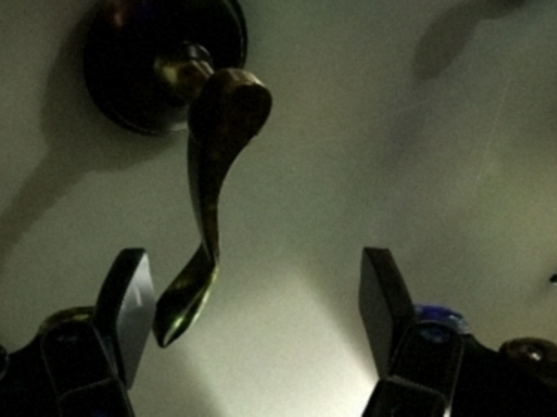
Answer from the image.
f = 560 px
Relative to the gripper, where exactly is pixel (477,297): left/right, above/below, ahead/behind? No need to be exact.
0.21 metres right / 0.22 metres down / 0.31 metres forward.
what sideways move puts the gripper in line with pixel (322,34)? No need to be exact.
0.03 metres right.
How far ahead of your fingertips is pixel (322,34), counting only the way the gripper faces? No need to be exact.
Roughly 0.11 metres.
